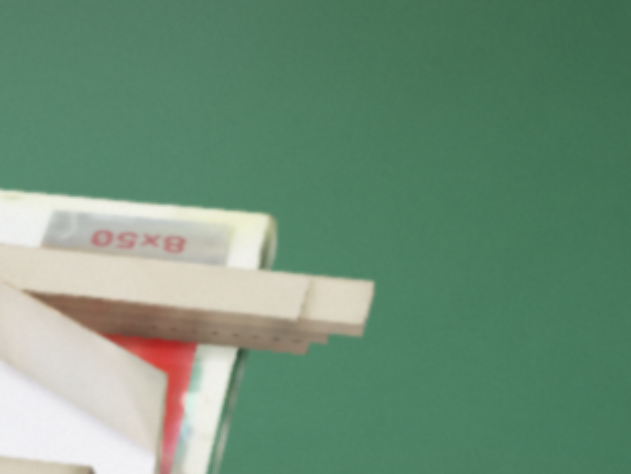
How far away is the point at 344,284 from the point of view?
10.364ft

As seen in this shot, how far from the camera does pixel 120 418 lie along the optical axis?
3038 millimetres

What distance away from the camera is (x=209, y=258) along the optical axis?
3.227 m

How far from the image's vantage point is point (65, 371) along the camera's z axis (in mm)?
3065

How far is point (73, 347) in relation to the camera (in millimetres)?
3054

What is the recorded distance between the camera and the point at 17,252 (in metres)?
3.171

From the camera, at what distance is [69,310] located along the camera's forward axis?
314.1cm

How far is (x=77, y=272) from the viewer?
124.14 inches

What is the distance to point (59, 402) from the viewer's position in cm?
306.8
